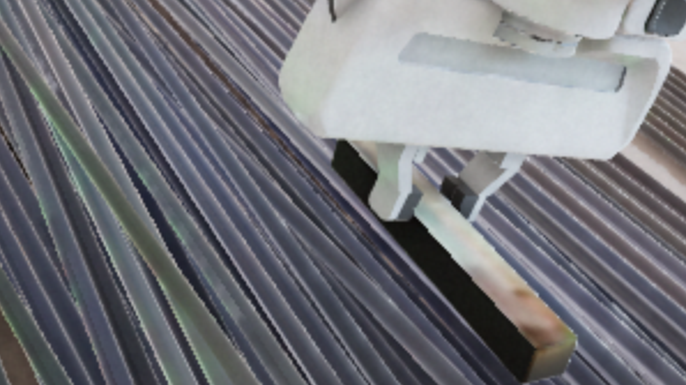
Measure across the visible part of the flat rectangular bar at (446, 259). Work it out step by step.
Physical span ≈ 3.1 cm
Endpoints: (428, 276), (476, 233)
Apparent span = √((476 − 428)² + (276 − 233)²) = 64 px
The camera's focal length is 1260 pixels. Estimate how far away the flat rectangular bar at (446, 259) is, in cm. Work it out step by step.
Depth = focal length × physical span ÷ apparent span = 1260 × 3.1 ÷ 64 = 61.0 cm
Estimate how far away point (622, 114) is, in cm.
62.7
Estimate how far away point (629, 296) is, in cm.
69.9
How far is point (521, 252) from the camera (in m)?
0.67
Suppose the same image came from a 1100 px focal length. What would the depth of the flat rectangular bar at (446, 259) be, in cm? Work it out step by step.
Depth = focal length × physical span ÷ apparent span = 1100 × 3.1 ÷ 64 = 53.3 cm
